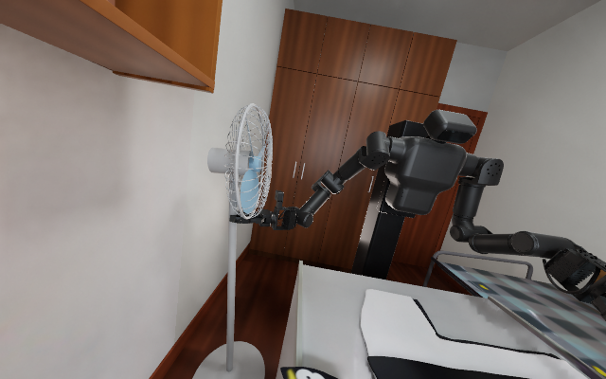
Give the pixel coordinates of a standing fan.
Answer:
(242, 365)

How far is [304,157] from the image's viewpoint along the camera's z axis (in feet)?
6.023

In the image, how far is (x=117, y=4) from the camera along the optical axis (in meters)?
0.416

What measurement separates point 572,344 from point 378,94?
6.062 ft

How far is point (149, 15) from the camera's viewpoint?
0.417 metres

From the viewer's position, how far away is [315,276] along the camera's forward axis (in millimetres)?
706

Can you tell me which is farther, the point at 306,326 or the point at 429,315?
the point at 429,315

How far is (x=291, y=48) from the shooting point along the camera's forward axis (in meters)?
1.678

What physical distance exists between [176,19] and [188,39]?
0.157 ft

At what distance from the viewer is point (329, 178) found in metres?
0.958

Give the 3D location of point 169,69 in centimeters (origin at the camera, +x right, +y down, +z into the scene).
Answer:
(-26.5, -23.7, 36.0)

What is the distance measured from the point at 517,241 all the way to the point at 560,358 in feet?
1.132

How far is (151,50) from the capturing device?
0.285 meters

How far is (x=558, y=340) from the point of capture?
29.49 inches

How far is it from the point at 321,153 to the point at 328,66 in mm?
795

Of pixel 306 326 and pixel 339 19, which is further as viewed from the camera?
pixel 339 19

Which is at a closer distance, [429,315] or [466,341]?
[466,341]

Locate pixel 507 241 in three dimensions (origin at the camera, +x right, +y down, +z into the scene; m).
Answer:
(0.714, 0.180, 0.634)
